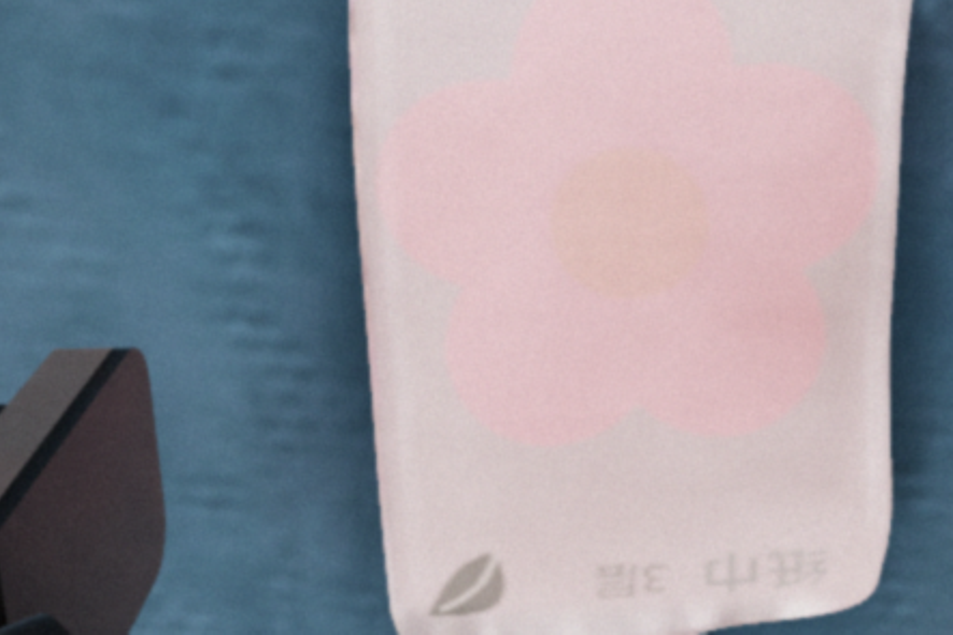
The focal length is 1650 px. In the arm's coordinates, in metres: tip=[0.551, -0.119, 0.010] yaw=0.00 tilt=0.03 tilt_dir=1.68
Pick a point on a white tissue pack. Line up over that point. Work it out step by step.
White tissue pack: pixel (661, 354)
Where the gripper would land: (628, 344)
Error right in the image ≈ 0.004 m
Error up in the image ≈ -0.001 m
Image right, in the arm's axes = (cos(yaw), sin(yaw)) = (cos(0.00), sin(0.00)) = (1.000, 0.000)
Image up, in the arm's axes = (-sin(yaw), cos(yaw)) = (0.000, 1.000)
Move = error right · image right + error up · image up = 0.004 · (1.000, 0.000) + (-0.001) · (0.000, 1.000) = (0.004, -0.001) m
Target = tip + move = (0.551, -0.119) + (0.004, -0.001) = (0.555, -0.120) m
Distance to move = √(0.004² + (-0.001)²) = 0.004 m
Lined up before the move (within 0.02 m)? 0.004 < 0.02, so yes
